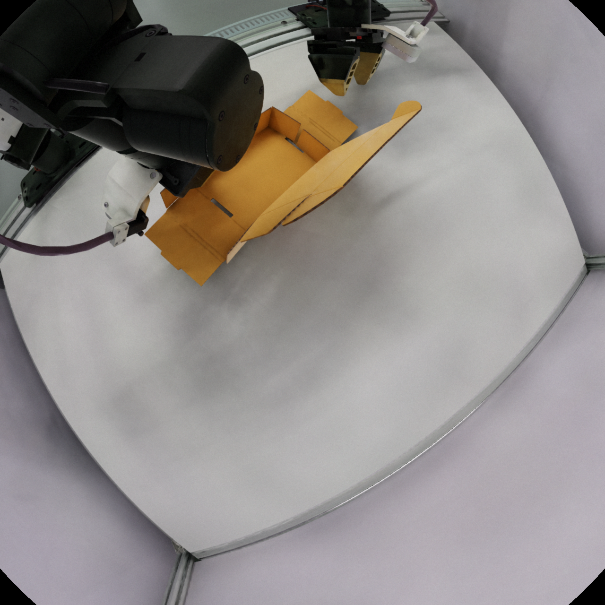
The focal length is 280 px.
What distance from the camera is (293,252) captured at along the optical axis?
1.179ft

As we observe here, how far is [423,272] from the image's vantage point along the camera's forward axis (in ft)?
1.234

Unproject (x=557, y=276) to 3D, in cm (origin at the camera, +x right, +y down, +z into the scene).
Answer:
(53.6, -5.5, 40.6)

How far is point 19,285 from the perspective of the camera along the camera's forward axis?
317mm

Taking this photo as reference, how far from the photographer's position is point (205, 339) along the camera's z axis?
1.160ft

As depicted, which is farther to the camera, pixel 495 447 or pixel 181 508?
pixel 181 508

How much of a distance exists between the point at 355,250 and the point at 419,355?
18.0 cm

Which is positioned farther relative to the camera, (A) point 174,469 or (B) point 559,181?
(B) point 559,181

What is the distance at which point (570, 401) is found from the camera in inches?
10.47

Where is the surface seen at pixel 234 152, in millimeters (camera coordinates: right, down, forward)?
(-37, -80, 131)

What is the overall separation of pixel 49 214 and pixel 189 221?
12.22 inches

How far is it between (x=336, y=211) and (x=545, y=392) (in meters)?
0.459

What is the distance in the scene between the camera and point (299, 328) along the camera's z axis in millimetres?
364

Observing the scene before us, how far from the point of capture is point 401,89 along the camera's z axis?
0.363 metres

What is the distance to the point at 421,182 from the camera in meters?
0.371

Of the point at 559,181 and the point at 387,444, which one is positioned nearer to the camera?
the point at 387,444

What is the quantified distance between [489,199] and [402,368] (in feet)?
1.077
